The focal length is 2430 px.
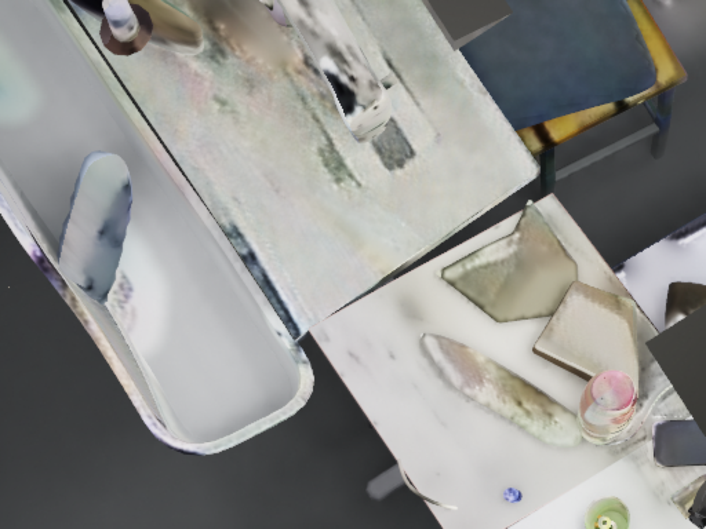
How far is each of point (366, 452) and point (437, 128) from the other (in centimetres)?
86.8

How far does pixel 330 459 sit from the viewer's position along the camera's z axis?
500.6 centimetres

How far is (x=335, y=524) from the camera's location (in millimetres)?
4970

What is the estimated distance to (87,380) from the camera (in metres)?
5.075

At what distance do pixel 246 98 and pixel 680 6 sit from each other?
1208 mm

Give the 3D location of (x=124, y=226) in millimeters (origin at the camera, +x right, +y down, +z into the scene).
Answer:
(-422, -70, 4500)

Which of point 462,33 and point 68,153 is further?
point 68,153

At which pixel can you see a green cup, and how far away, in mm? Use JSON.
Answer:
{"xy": [596, 506], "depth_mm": 4193}

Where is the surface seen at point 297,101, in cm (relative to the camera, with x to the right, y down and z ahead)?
(-10.2, -29.9, 445.8)

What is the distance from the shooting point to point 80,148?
15.160 ft

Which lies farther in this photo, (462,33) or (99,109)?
(99,109)

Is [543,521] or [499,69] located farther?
[499,69]

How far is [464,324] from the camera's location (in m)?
4.332

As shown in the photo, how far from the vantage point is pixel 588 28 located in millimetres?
4721

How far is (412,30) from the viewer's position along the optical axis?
14.698ft

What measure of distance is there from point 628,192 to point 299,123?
3.166 feet

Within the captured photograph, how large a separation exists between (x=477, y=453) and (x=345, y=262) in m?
0.422

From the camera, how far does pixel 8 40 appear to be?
4688 mm

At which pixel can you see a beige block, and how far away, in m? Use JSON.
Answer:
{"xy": [578, 321], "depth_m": 4.255}
